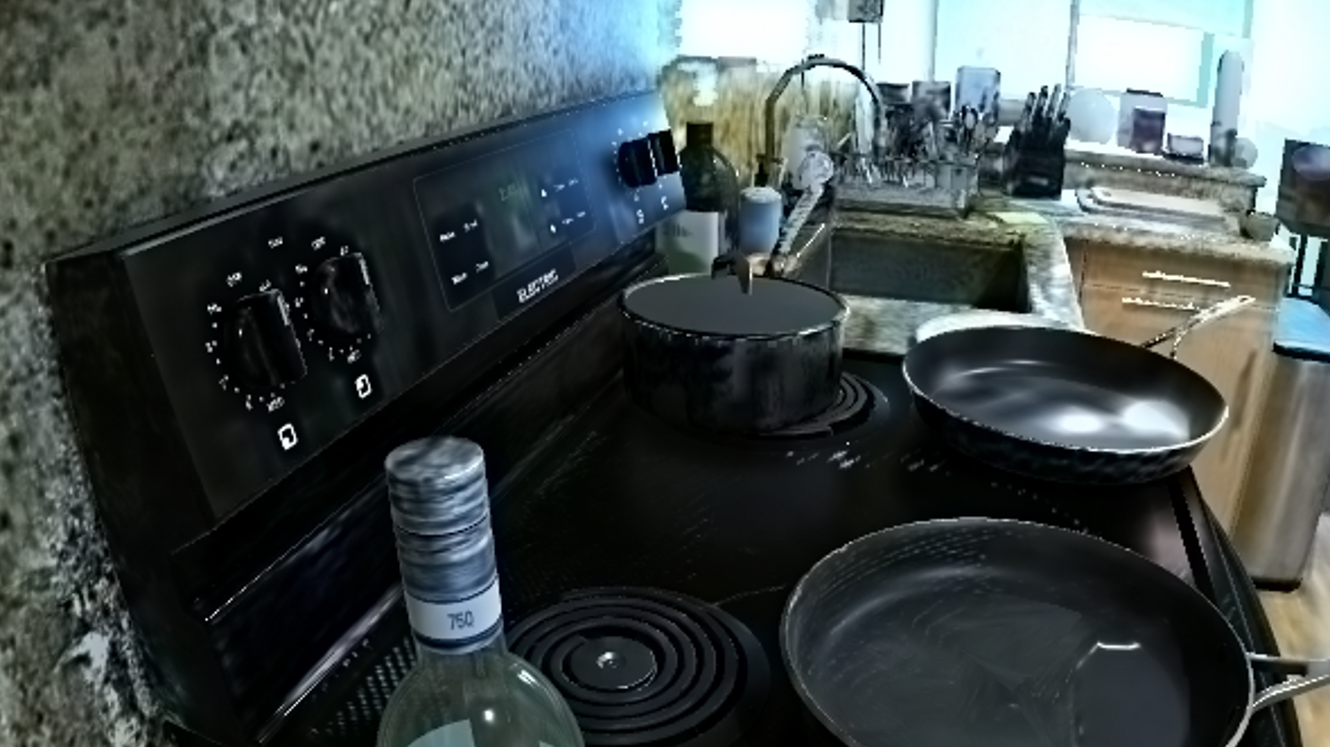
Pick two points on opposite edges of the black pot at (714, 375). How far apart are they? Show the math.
Actual size ≈ 20.0 cm
Edge pixels: (623, 371), (841, 360)
Size in pixels = √((841 - 623)² + (371 - 360)²) = 218 px
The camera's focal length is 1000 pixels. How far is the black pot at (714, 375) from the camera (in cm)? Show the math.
Distance from the camera = focal length · actual size / size in pixels = 1000 · 20.0 / 218 = 91.7 cm
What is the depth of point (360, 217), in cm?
55.5
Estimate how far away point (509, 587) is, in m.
0.661
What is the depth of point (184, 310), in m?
0.417
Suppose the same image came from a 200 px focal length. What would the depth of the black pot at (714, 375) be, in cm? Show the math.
Distance from the camera = focal length · actual size / size in pixels = 200 · 20.0 / 218 = 18.3 cm
